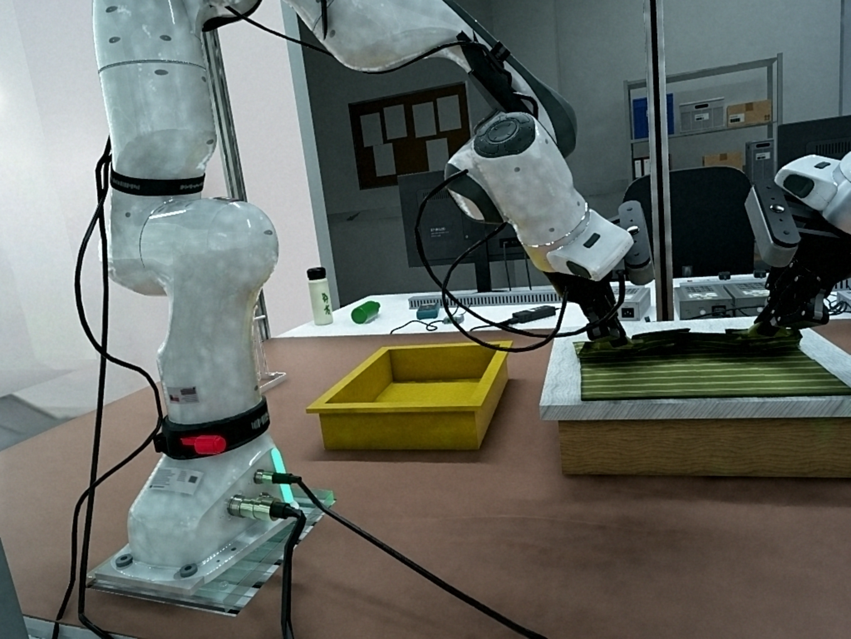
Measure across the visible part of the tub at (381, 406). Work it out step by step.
Real span: about 31.6 cm
Edge pixels: (320, 396), (501, 396)
Span in the image = 501 - 320 = 181 px
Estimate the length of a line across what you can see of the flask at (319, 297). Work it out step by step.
Real span: about 19.9 cm
Edge pixels: (315, 267), (324, 325)
Span in the image = sqrt((324 - 315)^2 + (325 - 267)^2) = 59 px
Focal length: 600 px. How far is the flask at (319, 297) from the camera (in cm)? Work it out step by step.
Distance from the camera = focal length * real span / span in the image = 600 * 19.9 / 59 = 202.4 cm
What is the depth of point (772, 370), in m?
0.762
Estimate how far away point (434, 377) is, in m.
1.245
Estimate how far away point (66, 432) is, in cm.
121.1
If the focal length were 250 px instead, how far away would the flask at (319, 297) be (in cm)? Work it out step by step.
Distance from the camera = focal length * real span / span in the image = 250 * 19.9 / 59 = 84.3 cm
